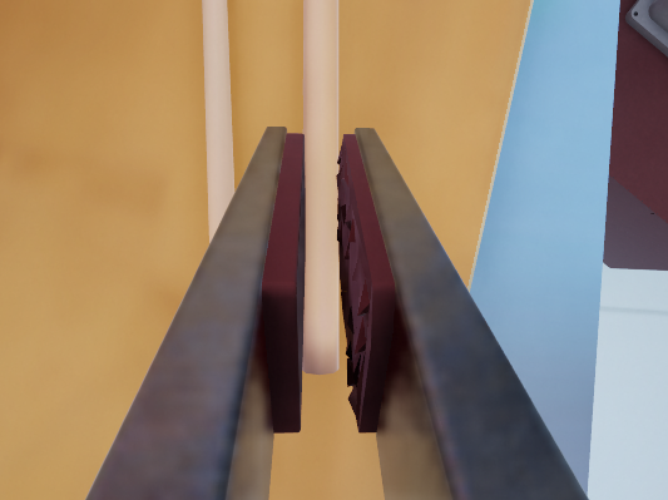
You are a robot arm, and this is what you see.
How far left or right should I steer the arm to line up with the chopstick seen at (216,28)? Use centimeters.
left 2.4
